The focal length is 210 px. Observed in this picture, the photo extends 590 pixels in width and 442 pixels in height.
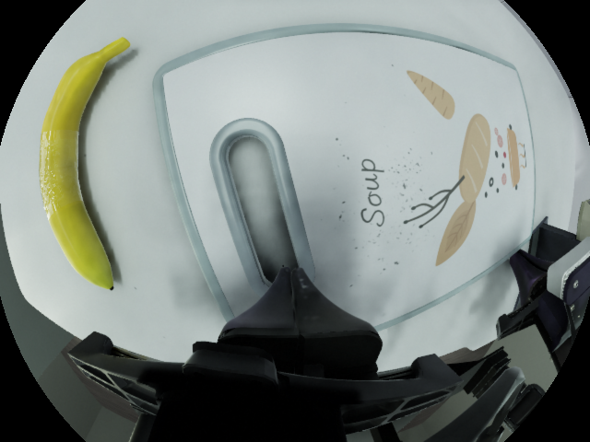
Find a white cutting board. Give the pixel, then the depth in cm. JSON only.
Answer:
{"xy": [407, 122], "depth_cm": 10.7}

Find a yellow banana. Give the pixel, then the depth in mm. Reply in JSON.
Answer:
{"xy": [61, 197], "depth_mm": 78}

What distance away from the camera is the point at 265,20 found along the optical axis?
9.3cm

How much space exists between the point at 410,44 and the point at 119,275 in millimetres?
282

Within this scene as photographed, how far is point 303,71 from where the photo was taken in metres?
0.096

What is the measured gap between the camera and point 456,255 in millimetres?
134

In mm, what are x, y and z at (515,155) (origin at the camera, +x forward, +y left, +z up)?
(119, -223, 67)

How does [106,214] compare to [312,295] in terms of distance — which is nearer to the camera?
[312,295]

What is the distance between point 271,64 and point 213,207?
0.087m

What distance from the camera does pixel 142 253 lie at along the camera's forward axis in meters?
0.123

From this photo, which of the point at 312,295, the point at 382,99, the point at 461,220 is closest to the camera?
the point at 312,295

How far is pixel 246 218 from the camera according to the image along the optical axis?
124mm

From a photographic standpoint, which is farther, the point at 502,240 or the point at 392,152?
the point at 502,240

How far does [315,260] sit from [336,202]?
0.036 meters

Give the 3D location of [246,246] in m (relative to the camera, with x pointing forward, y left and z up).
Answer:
(0.116, 0.027, -0.014)

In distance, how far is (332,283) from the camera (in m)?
0.127

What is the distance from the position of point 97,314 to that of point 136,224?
13.5 cm

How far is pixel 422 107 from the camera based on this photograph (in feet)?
0.345

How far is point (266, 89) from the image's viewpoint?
9.7 cm
